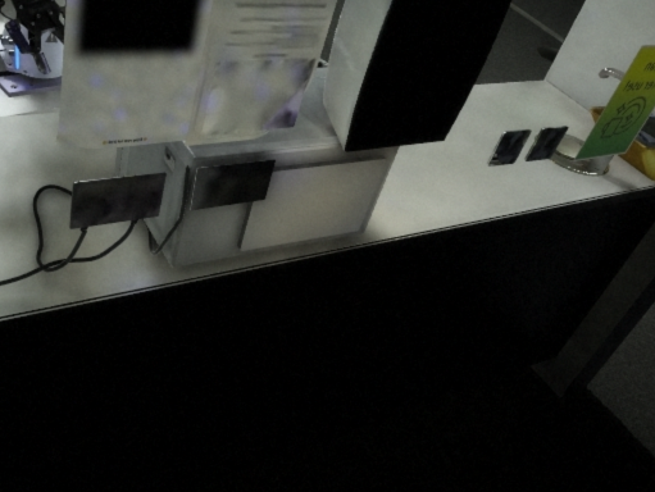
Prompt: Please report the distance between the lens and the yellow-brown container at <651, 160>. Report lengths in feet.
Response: 7.0

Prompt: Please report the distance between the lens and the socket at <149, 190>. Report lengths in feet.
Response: 3.6

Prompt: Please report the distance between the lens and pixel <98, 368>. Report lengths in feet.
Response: 4.3

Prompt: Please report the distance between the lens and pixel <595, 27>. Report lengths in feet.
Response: 7.8

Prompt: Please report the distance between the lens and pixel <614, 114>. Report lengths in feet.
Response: 5.7

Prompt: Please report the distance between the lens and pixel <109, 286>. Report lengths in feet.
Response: 4.0

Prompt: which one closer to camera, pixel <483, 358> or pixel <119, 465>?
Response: pixel <119, 465>

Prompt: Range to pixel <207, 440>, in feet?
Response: 5.6

